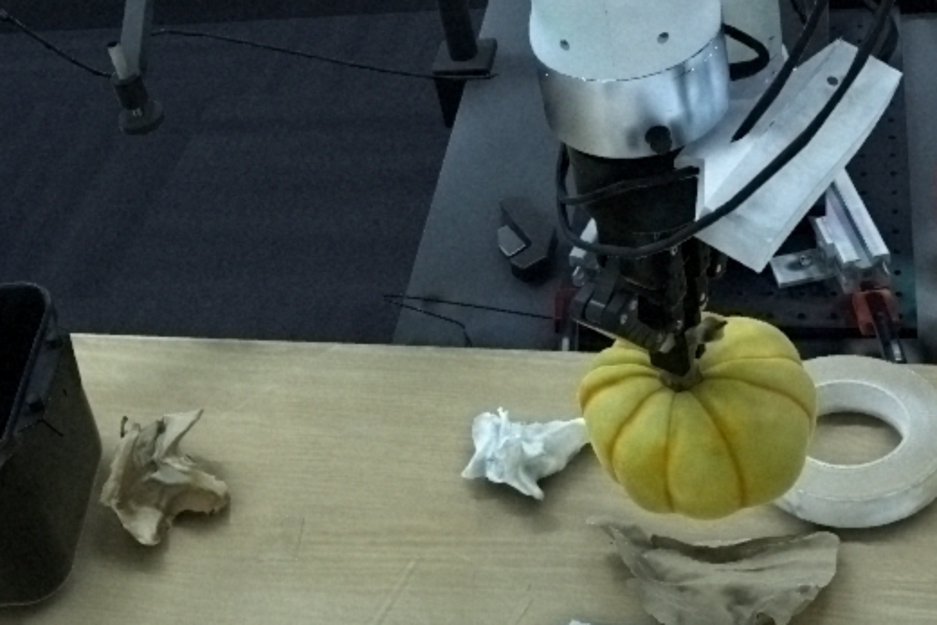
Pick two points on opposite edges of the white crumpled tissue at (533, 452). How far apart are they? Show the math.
Actual span ≈ 7.0 cm
Endpoints: (474, 439), (569, 460)
Span in the image = √((569 - 474)² + (460 - 439)²) = 97 px
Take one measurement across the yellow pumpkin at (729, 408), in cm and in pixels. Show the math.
Actual span ≈ 12.5 cm
Endpoints: (596, 454), (812, 381)
Span in the image = √((812 - 596)² + (454 - 381)²) = 228 px
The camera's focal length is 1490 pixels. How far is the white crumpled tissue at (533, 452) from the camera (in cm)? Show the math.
Depth = focal length · actual span / span in the image = 1490 · 7.0 / 97 = 107.5 cm
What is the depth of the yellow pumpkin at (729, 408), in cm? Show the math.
Depth = focal length · actual span / span in the image = 1490 · 12.5 / 228 = 81.7 cm
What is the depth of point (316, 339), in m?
2.465
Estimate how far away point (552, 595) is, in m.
0.992
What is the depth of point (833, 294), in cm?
125.4
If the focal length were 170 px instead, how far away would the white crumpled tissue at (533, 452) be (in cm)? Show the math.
Depth = focal length · actual span / span in the image = 170 · 7.0 / 97 = 12.3 cm
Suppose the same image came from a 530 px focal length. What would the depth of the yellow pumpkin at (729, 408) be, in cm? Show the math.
Depth = focal length · actual span / span in the image = 530 · 12.5 / 228 = 29.1 cm
